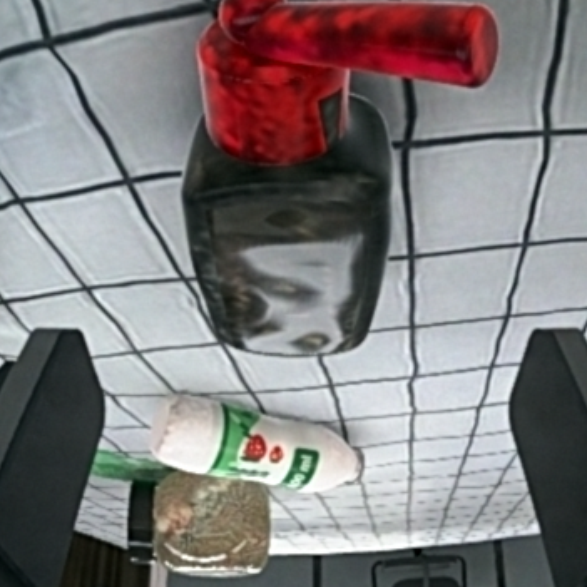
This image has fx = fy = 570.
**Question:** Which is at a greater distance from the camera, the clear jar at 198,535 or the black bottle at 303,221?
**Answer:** The clear jar

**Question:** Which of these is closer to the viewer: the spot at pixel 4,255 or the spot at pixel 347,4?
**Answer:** The spot at pixel 347,4

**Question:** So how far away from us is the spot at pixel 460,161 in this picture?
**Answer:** 146 mm

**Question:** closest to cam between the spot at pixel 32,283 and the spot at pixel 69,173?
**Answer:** The spot at pixel 69,173

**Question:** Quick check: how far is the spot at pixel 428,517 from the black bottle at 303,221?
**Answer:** 523 mm

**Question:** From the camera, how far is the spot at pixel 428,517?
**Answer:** 557 mm

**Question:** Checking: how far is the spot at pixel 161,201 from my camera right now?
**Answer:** 160 mm

